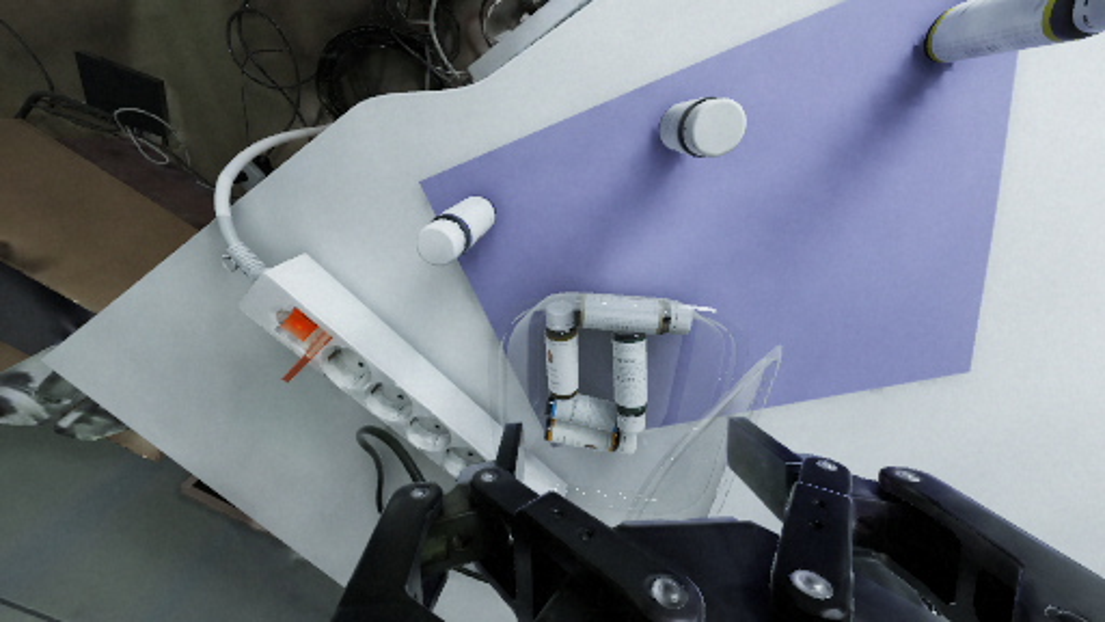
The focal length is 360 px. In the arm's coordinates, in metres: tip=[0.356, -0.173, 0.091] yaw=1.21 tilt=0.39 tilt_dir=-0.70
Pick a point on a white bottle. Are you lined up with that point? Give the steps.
White bottle: at (976, 37)
Spot straight below the gripper: (611, 327)
Gap right in the image ≈ 0.147 m
Gap up in the image ≈ 0.155 m
Image right, in the arm's axes = (cos(yaw), sin(yaw)) = (cos(1.21), sin(1.21)) = (0.353, 0.936)
Image up, in the arm's axes = (-sin(yaw), cos(yaw)) = (-0.936, 0.353)
Move = gap right × image right + gap up × image up = 0.147 × (0.353, 0.936) + 0.155 × (-0.936, 0.353) = (-0.093, 0.192) m
New position = tip + move = (0.356, -0.173) + (-0.093, 0.192) = (0.263, 0.019) m
Length of the move = √((-0.093)² + 0.192²) = 0.213 m
Lined up (within 0.02 m)? 0.213 ≥ 0.02, so no
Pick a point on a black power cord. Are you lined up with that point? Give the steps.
Black power cord: at (408, 465)
Spot straight below the gripper: (611, 327)
Gap right in the image ≈ -0.135 m
Gap up in the image ≈ -0.081 m
Image right, in the arm's axes = (cos(yaw), sin(yaw)) = (cos(1.21), sin(1.21)) = (0.353, 0.936)
Image up, in the arm's axes = (-sin(yaw), cos(yaw)) = (-0.936, 0.353)
Move = gap right × image right + gap up × image up = -0.135 × (0.353, 0.936) + (-0.081) × (-0.936, 0.353) = (0.028, -0.155) m
New position = tip + move = (0.356, -0.173) + (0.028, -0.155) = (0.384, -0.328) m
Length of the move = √(0.028² + (-0.155)²) = 0.158 m
Lined up (within 0.02 m)? 0.158 ≥ 0.02, so no
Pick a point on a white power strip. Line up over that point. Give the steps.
White power strip: at (339, 316)
Spot straight below the gripper: (611, 327)
Gap right in the image ≈ -0.202 m
Gap up in the image ≈ -0.001 m
Image right, in the arm's axes = (cos(yaw), sin(yaw)) = (cos(1.21), sin(1.21)) = (0.353, 0.936)
Image up, in the arm's axes = (-sin(yaw), cos(yaw)) = (-0.936, 0.353)
Move = gap right × image right + gap up × image up = -0.202 × (0.353, 0.936) + (-0.001) × (-0.936, 0.353) = (-0.070, -0.189) m
New position = tip + move = (0.356, -0.173) + (-0.070, -0.189) = (0.286, -0.362) m
Length of the move = √((-0.070)² + (-0.189)²) = 0.202 m
Lined up already (within 0.02 m)? 0.202 ≥ 0.02, so no
